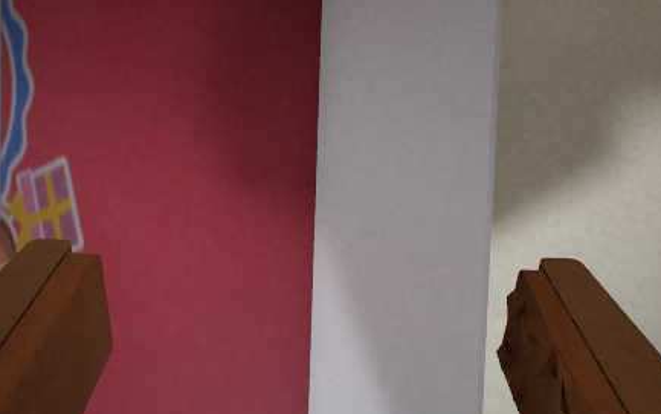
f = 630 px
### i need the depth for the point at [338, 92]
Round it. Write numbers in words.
eight centimetres

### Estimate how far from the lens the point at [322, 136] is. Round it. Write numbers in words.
nine centimetres

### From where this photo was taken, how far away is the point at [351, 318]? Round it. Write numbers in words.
seven centimetres

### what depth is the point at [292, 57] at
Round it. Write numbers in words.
nine centimetres

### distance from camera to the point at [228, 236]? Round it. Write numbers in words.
nine centimetres

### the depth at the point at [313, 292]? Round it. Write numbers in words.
nine centimetres

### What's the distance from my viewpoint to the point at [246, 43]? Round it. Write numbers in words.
nine centimetres

